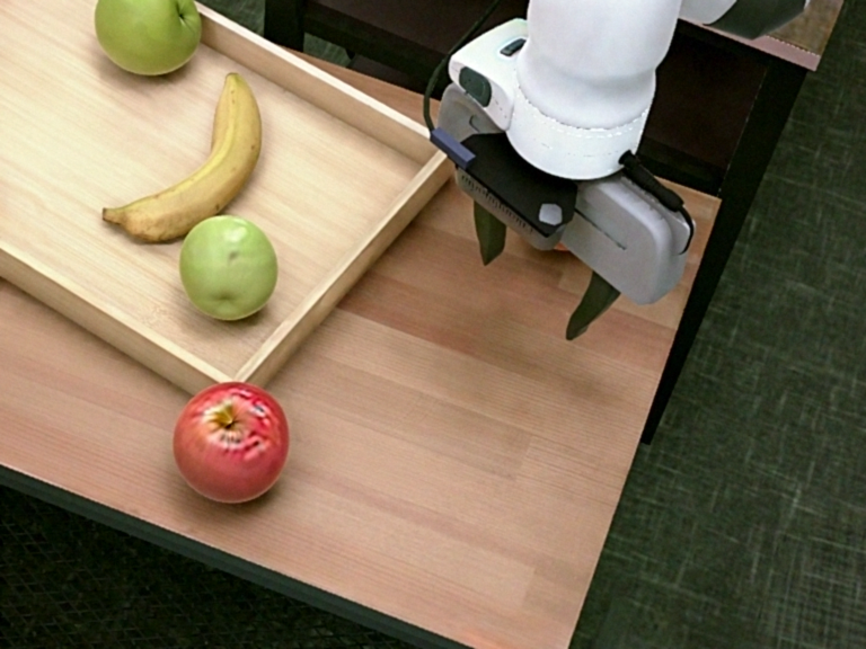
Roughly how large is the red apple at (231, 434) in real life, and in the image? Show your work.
Physical size ≈ 7.8 cm
Edge pixels: (231, 382), (231, 502)
Size in the image = 502 - 382 = 120 px
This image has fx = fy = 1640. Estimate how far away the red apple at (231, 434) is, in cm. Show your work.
Depth = focal length · physical size / size in the image = 1640 · 7.8 / 120 = 106.6 cm
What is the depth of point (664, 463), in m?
1.746
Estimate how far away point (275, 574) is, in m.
1.083
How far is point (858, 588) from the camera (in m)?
1.684
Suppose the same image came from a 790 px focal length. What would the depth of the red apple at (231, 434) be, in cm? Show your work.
Depth = focal length · physical size / size in the image = 790 · 7.8 / 120 = 51.4 cm
